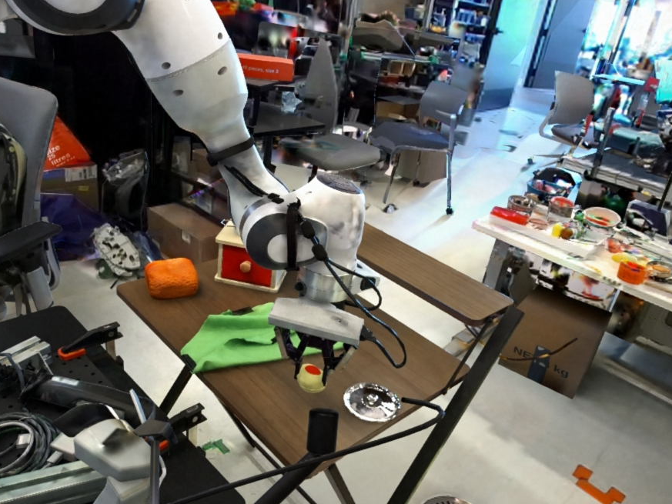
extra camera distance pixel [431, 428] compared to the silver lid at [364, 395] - 98.1 cm.
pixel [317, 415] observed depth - 46.8 cm.
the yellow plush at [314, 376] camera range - 92.7 cm.
